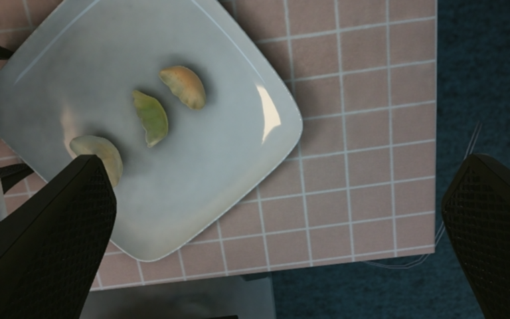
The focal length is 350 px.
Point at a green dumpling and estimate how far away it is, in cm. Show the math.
Pixel: (147, 111)
Endpoints: (144, 94), (160, 140)
Size in pixels = sqrt((160 - 144)^2 + (140 - 94)^2) = 49 px
Real size: about 4.5 cm
Distance from the camera = focal length * real size / size in pixels = 350 * 4.5 / 49 = 32.1 cm
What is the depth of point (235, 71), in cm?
33.4
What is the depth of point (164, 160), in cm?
35.2
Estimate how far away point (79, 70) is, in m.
0.330
